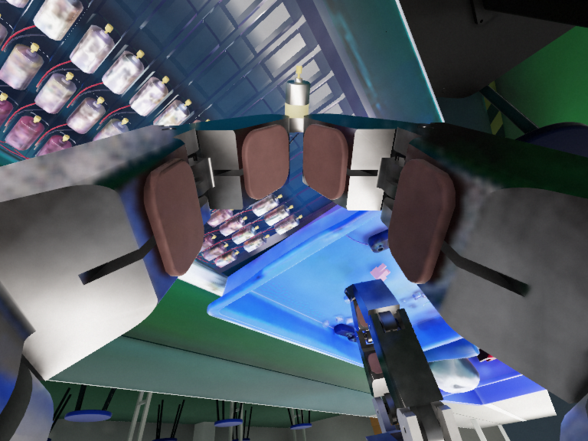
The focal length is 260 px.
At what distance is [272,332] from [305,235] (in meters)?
0.182

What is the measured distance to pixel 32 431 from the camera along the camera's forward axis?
38 millimetres

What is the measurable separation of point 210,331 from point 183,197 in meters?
0.467

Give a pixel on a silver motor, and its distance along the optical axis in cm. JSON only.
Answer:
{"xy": [262, 204], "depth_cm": 22.5}

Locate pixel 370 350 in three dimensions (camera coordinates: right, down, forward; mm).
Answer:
(94, 162, 322)

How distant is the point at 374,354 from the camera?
0.317 metres

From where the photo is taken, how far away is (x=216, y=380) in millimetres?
680

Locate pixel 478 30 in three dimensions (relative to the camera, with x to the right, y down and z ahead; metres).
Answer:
(0.440, -0.459, 0.633)

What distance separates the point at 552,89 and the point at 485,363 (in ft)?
3.500

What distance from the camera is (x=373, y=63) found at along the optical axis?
187 mm

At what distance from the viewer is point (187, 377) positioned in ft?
2.086

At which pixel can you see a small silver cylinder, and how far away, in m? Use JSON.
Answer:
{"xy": [295, 96], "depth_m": 0.122}

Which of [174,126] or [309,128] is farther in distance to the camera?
[309,128]

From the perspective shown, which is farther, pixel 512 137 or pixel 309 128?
pixel 512 137

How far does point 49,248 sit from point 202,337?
0.508 meters

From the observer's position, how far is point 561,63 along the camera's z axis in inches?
38.13

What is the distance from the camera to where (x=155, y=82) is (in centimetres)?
14.9

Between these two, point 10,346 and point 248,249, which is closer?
point 10,346

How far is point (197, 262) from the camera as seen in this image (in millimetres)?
320
